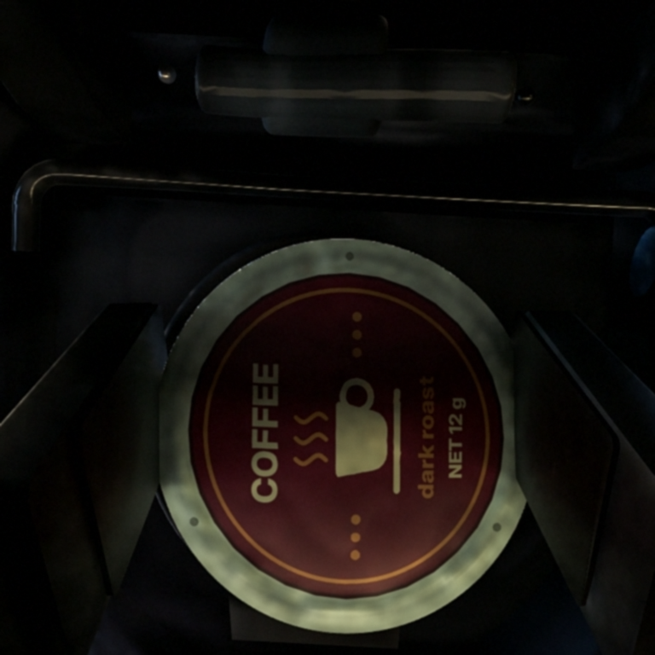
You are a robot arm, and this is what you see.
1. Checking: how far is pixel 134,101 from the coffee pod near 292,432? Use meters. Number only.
0.083
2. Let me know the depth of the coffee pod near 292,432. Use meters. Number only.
0.074
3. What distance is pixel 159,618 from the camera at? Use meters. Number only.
0.103
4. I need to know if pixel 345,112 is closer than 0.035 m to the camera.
No
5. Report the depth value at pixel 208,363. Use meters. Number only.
0.074
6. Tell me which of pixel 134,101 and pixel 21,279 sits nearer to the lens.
pixel 21,279
